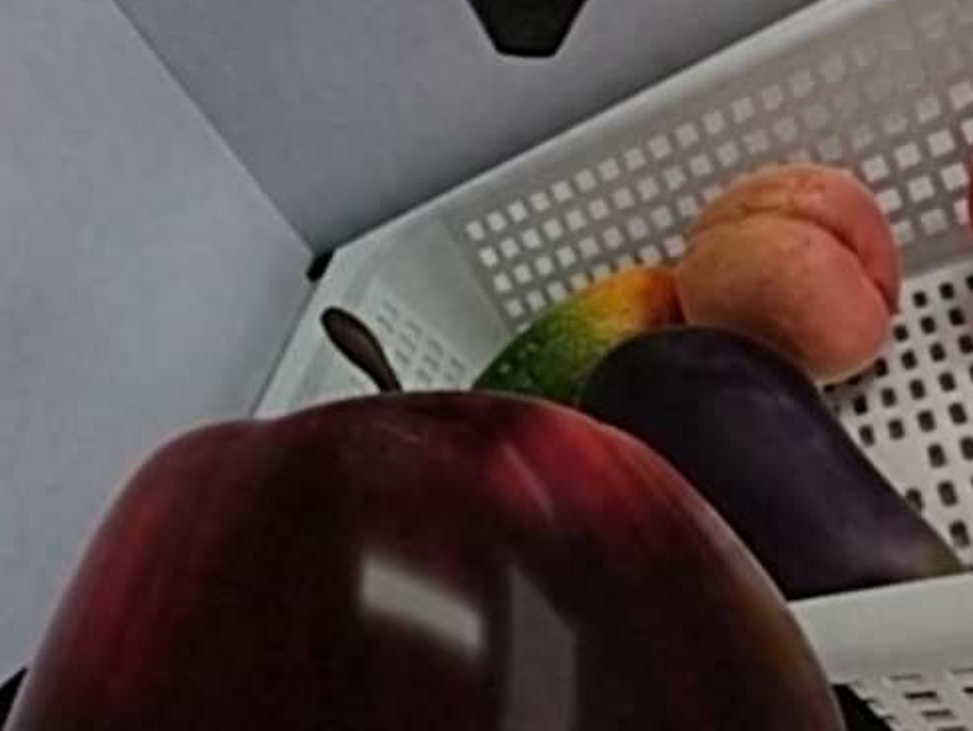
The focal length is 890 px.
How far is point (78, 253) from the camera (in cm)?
59.9
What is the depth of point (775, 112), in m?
0.344
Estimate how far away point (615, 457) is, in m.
0.067
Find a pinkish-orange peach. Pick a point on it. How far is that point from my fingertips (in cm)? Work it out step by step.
Where the fingertips would meet: at (436, 715), depth ≈ 9.5 cm
Pinkish-orange peach: at (743, 249), depth ≈ 30.0 cm
Forward = object depth - fingertip depth = 30.0 - 9.5 = 20.5 cm
Right of the fingertips ≈ 10.6 cm
Down from the fingertips ≈ -6.6 cm
Straight-line distance = √(forward² + right² + down²) = √(20.5² + 10.6² + (-6.6)²) = 24.0 cm
